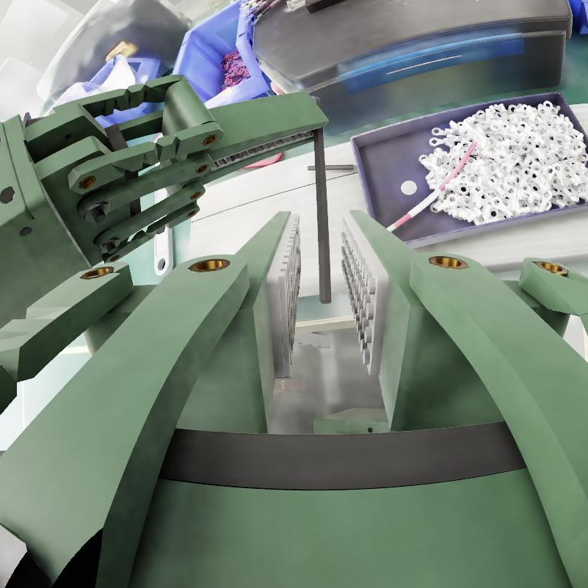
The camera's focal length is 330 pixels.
Q: Which is closest to the camera between the point at (390, 524) and the dark grey hex key at (325, 249)?
A: the point at (390, 524)
Q: Say how far the point at (407, 239) is from the dark grey hex key at (325, 249).
A: 4.1 inches
Q: How far does the camera sit from the point at (371, 302)?
A: 2.5 inches
Q: what is distance of the point at (535, 549) to the camera
A: 0.5 inches
Q: What is the true 3D distance from the point at (473, 224) to the point at (390, 524)?
A: 9.3 inches
Q: How far is the point at (473, 224) from me, looking through this camera?
A: 8.2 inches
